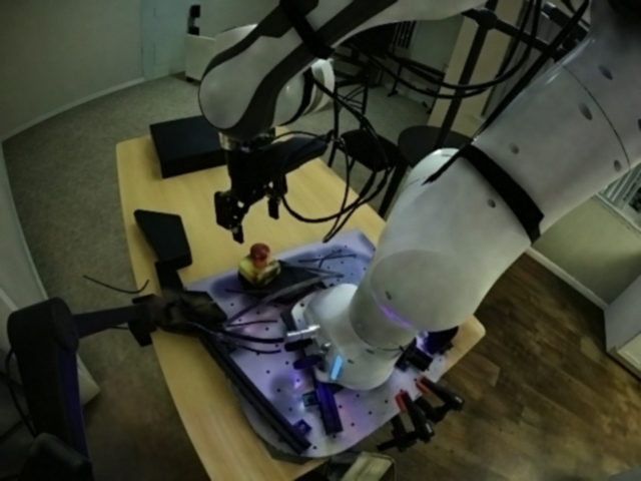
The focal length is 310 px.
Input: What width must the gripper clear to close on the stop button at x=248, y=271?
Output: I'd estimate 8.7 centimeters.
